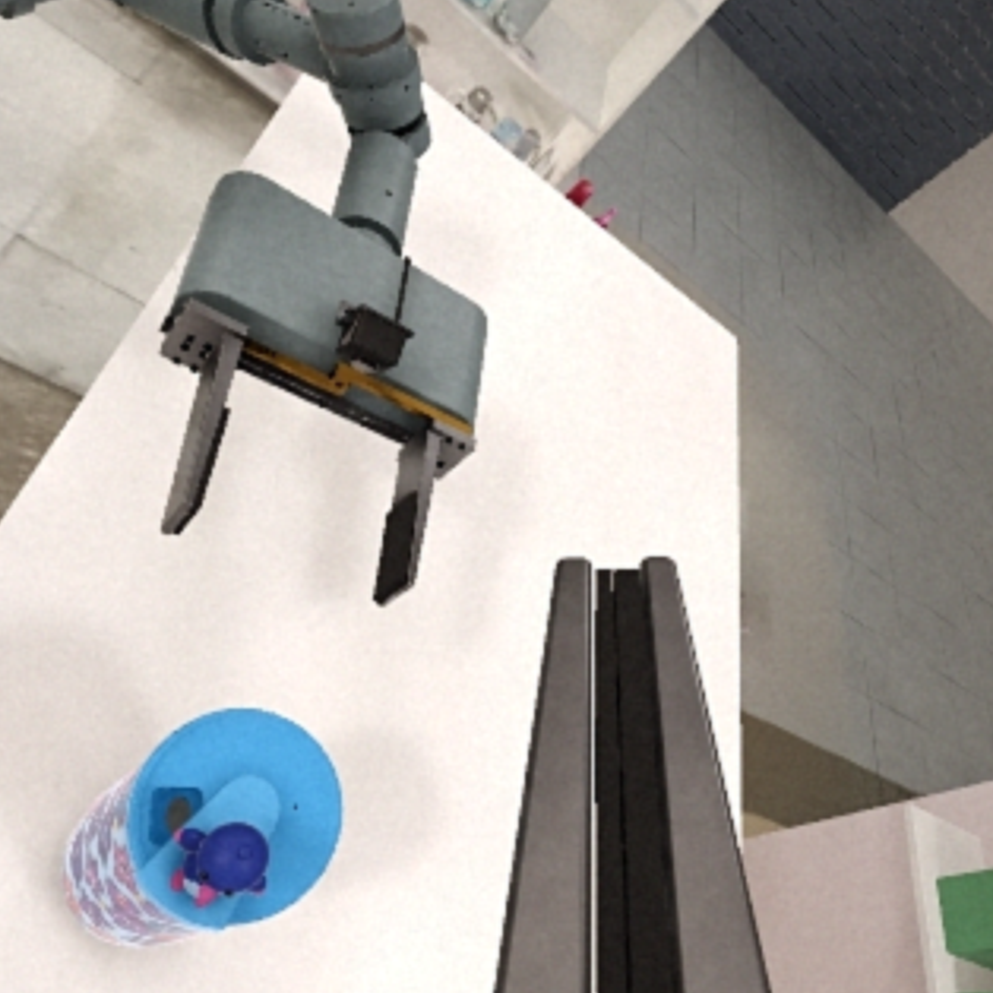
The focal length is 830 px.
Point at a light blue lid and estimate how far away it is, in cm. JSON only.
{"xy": [251, 830], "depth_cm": 27.5}
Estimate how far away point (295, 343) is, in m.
0.395
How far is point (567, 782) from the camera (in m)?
0.071
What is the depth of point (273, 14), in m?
0.516
